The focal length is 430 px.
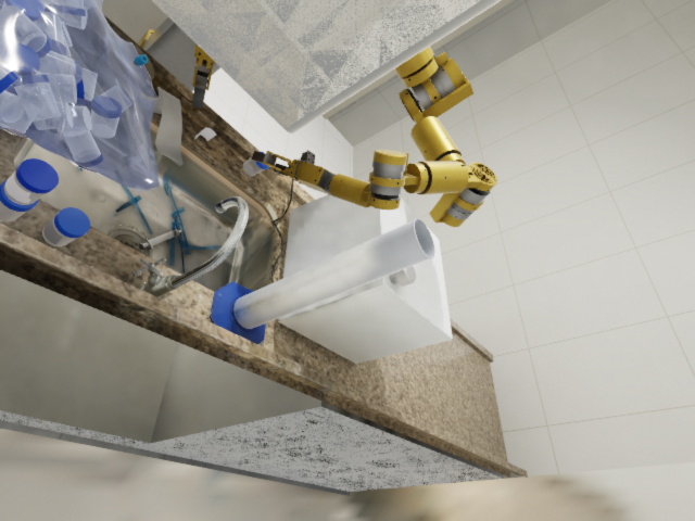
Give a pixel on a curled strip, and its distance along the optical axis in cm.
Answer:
[165,130], 89.5 cm

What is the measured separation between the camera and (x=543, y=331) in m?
2.126

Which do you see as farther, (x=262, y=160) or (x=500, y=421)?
(x=500, y=421)

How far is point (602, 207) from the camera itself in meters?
2.247

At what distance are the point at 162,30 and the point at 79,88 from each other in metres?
0.517

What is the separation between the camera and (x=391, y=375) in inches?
53.63

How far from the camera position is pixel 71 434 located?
136.9 cm

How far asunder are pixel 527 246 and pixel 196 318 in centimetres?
208.8

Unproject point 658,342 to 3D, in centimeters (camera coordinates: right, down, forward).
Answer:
(130.5, 34.4, 181.8)

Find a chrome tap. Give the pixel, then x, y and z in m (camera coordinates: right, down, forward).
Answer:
(166, 284), at (-0.304, 0.041, 0.729)

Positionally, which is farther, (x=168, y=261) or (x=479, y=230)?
(x=479, y=230)

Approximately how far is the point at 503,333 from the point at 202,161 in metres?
1.781

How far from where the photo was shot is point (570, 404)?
6.249 feet

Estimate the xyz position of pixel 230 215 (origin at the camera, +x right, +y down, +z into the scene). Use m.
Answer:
(-0.321, -0.124, 1.192)

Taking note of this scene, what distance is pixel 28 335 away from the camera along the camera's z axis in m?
1.269

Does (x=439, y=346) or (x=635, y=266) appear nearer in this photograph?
(x=439, y=346)

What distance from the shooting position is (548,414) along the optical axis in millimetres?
1938

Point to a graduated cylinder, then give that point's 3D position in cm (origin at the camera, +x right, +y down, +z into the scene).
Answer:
[358,268], at (1.9, 1.4, 73.0)

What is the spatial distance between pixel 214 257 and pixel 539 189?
231.7cm

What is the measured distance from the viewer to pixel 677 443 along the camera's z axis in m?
1.630
